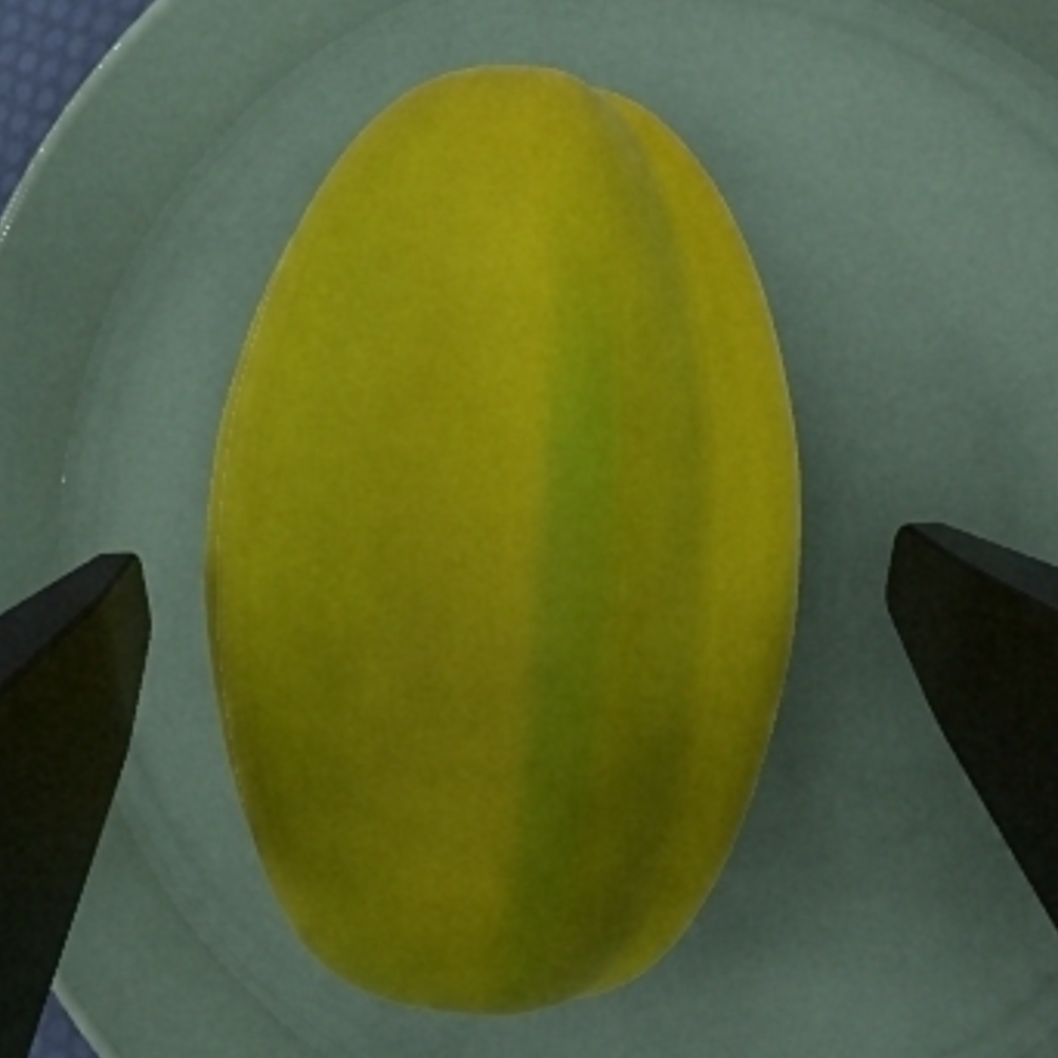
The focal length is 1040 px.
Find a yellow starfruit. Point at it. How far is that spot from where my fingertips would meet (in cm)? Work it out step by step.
Where the fingertips would meet: pixel (515, 583), depth ≈ 11.4 cm
Yellow starfruit: pixel (481, 388), depth ≈ 8.8 cm
Forward = object depth − fingertip depth = 8.8 − 11.4 = -2.6 cm
Right of the fingertips ≈ -0.6 cm
Down from the fingertips ≈ -2.0 cm
Straight-line distance = √(forward² + right² + down²) = √((-2.6)² + (-0.6)² + (-2.0)²) = 3.3 cm
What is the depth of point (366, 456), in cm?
8.8
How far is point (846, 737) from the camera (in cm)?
13.6
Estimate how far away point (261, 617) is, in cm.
9.1
